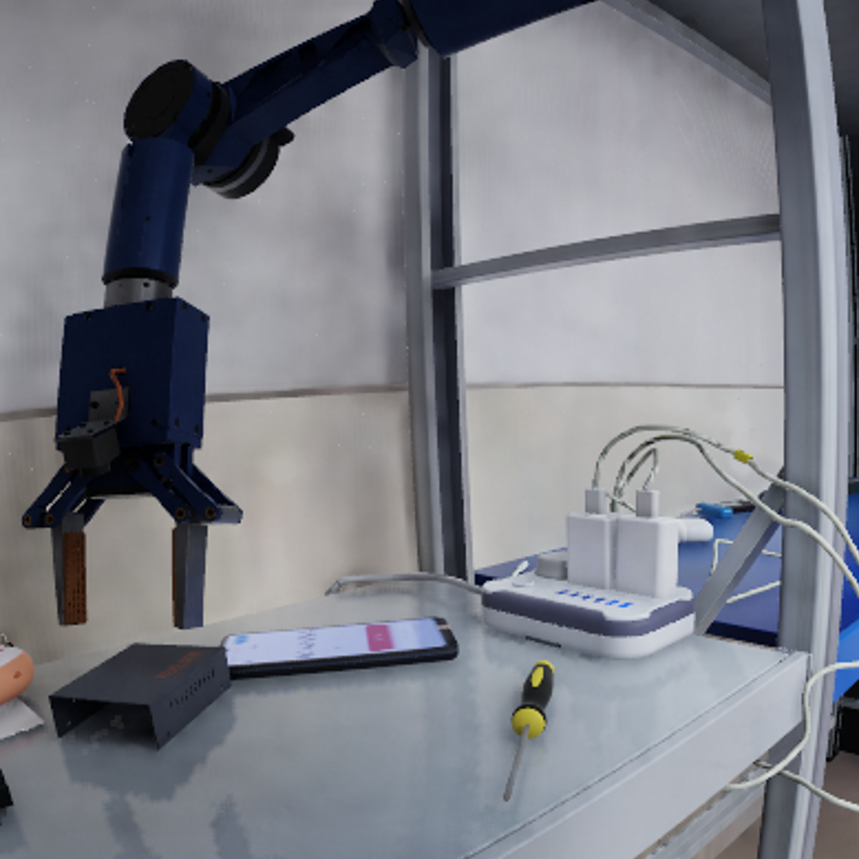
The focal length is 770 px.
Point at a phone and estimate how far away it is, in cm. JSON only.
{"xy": [414, 634], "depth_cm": 52.0}
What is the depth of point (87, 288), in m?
0.501
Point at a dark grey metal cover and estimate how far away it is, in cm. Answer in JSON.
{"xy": [124, 685], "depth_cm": 37.7}
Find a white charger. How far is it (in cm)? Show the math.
Location: (590, 566)
Edge pixels: (586, 587), (596, 488)
Span in pixels = sqrt((596 - 586)^2 + (587 - 488)^2) = 100 px
Physical span: about 7.2 cm
Distance = focal length * physical span / span in pixels = 770 * 7.2 / 100 = 55.4 cm
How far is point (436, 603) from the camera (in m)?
0.636
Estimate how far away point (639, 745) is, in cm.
36.9
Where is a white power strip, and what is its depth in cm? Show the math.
Location: (559, 610)
Edge pixels: (481, 604), (693, 629)
Span in pixels = sqrt((693 - 481)^2 + (629 - 604)^2) = 213 px
Physical span: about 15.4 cm
Distance = focal length * physical span / span in pixels = 770 * 15.4 / 213 = 55.7 cm
